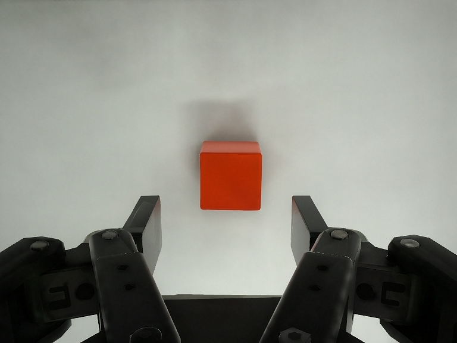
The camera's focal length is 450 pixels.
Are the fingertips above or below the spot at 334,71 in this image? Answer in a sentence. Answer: In the image, the fingertips are below the spot at 334,71.
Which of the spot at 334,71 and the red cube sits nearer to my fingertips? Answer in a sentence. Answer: Closest is the red cube.
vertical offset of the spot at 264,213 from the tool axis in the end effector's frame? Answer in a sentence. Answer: The gripper should go 2.6 cm down.
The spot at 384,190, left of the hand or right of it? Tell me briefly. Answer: Should be right.
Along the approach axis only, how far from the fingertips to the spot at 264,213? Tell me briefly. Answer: 7.0 cm.
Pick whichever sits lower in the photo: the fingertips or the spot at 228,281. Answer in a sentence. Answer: The spot at 228,281 is lower in the photo.
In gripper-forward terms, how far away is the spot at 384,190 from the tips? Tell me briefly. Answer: Approx. 7.0 cm.
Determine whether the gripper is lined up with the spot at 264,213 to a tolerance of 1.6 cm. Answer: no
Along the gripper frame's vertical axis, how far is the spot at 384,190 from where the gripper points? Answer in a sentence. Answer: Go 1.3 cm down.
